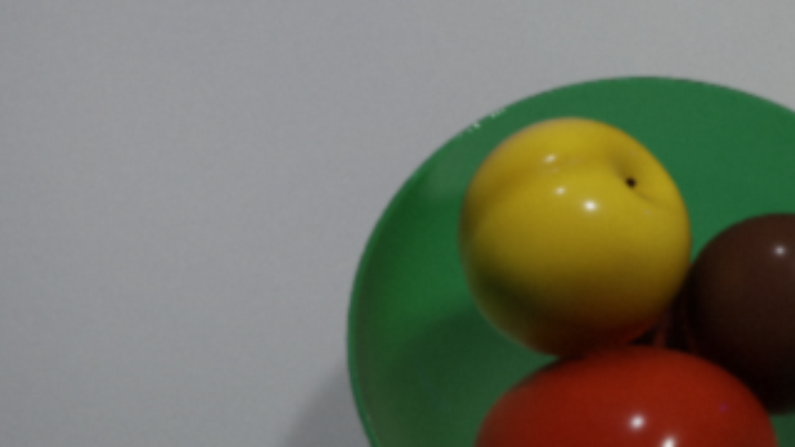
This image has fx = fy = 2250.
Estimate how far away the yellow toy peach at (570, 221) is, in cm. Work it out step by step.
True size: about 5.9 cm
Endpoints: (545, 121), (602, 350)
Apparent size = sqrt((602 - 545)^2 + (350 - 121)^2) = 236 px
Depth = focal length * true size / apparent size = 2250 * 5.9 / 236 = 56.2 cm
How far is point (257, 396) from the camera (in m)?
0.634
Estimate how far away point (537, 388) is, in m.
0.562
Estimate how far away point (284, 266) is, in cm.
65.5
